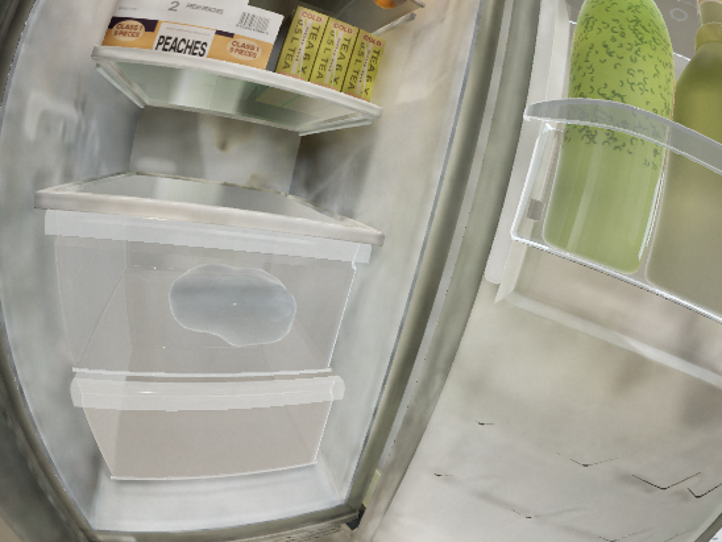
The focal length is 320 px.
How much distance separates the camera from the fridge drawer located at (276, 280) in cm? Answer: roughly 38.1 centimeters
distance from camera to the spot at (642, 332) in cm? Answer: roughly 23.6 centimeters
the depth at the spot at (459, 156) in cm? Answer: roughly 33.8 centimeters
For this image, determine the depth of the spot at (528, 281). Answer in cm. Answer: roughly 30.1 centimeters
Next, the distance between the fridge drawer located at (276, 280) and the spot at (669, 431). Answer in cm. Answer: roughly 47.3 centimeters
